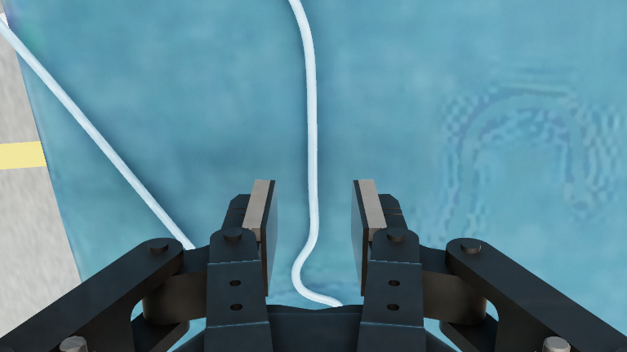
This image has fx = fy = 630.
The depth at point (474, 279) is 0.15 m.
The depth of point (310, 215) exceeds that of point (72, 345) by 0.15 m.
Behind point (245, 300), at a greater camera distance, sits point (373, 234), by 0.04 m.
The camera is separated from point (433, 310) by 0.16 m.
distance from point (433, 310) to point (474, 279) is roughly 0.02 m
